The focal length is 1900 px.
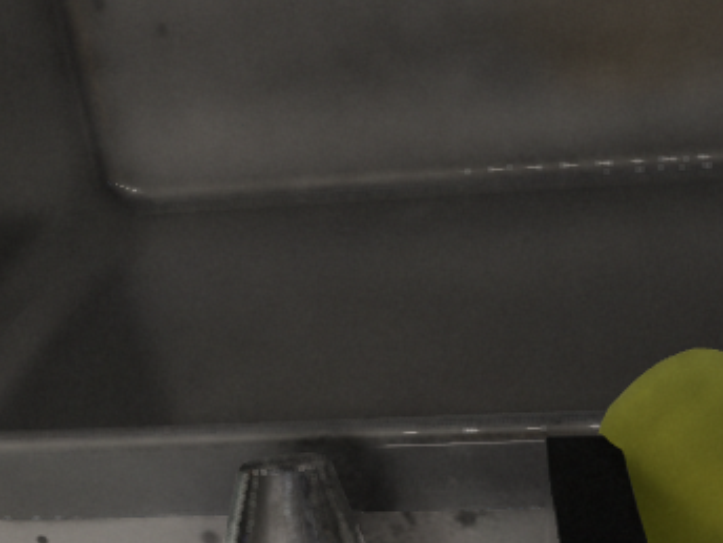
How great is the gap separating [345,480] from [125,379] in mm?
40

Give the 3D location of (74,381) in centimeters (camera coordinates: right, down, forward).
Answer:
(-4.4, 1.7, 29.0)

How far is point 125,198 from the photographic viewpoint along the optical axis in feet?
1.107

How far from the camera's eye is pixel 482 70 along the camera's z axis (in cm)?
31.4

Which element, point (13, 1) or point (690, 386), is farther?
point (13, 1)

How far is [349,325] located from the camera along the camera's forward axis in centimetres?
29.0

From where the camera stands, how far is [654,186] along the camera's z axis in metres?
0.311

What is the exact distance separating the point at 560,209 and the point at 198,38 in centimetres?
6.8

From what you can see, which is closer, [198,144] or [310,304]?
[310,304]

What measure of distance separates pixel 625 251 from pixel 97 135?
0.098 meters

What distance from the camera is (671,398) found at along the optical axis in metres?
0.160

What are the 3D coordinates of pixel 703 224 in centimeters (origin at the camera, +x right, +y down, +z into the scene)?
(5.4, -0.7, 29.7)

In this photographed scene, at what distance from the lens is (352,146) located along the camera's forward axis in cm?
32.5

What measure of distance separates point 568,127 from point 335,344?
59mm

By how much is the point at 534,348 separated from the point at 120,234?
0.291 ft

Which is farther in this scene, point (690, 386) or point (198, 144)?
point (198, 144)

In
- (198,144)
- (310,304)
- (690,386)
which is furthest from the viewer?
(198,144)

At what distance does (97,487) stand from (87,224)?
6.3 centimetres

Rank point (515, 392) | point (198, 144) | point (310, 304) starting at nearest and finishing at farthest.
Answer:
1. point (515, 392)
2. point (310, 304)
3. point (198, 144)

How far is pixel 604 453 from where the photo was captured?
0.160 meters

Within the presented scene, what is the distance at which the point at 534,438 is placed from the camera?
260 millimetres

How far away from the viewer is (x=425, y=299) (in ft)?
0.959

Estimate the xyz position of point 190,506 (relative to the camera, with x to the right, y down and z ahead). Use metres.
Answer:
(-0.025, 0.034, 0.280)
